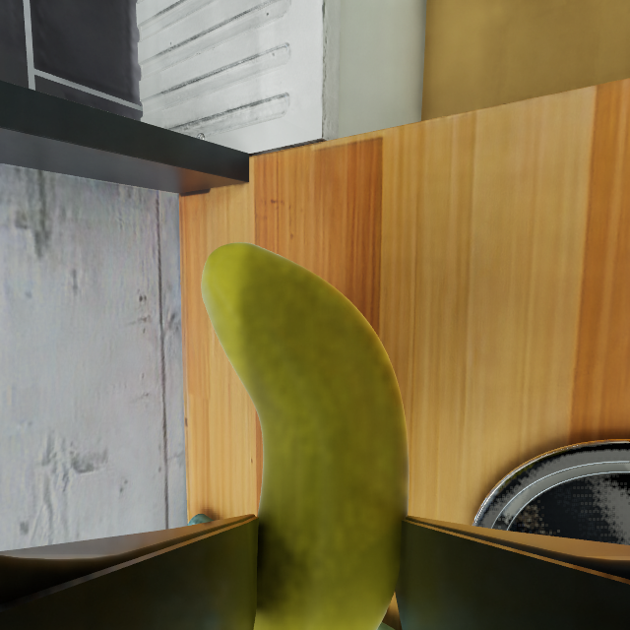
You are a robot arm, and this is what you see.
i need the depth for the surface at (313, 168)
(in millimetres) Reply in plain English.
That's 157 mm.
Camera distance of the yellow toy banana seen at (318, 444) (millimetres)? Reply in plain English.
I'd say 71 mm.
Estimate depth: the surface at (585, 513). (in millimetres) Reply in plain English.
Its depth is about 113 mm.
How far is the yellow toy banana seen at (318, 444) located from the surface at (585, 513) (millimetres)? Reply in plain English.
Close to 90 mm.
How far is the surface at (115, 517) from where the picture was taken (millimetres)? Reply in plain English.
It's about 192 mm away.
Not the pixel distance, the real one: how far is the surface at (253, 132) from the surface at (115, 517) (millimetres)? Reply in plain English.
Looks like 184 mm.
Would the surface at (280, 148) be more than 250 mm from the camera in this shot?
no
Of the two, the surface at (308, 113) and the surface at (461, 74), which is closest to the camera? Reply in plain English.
The closer one is the surface at (308, 113).
